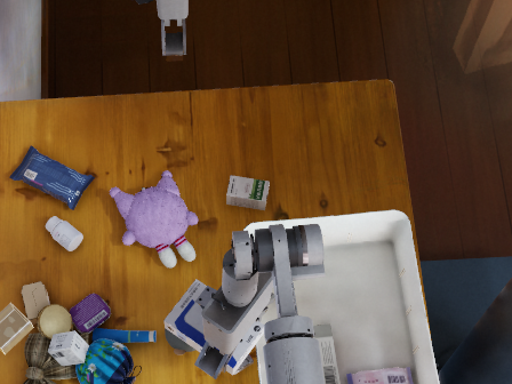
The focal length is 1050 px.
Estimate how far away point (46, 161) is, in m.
1.63
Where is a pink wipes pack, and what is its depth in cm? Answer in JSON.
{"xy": [402, 377], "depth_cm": 147.0}
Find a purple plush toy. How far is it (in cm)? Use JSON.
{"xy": [166, 222], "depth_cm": 155.4}
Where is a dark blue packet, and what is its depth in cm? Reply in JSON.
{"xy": [71, 193], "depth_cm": 160.9}
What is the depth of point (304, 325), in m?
1.05
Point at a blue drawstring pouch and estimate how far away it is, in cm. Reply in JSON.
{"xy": [106, 359], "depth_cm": 149.3}
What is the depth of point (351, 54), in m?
2.44
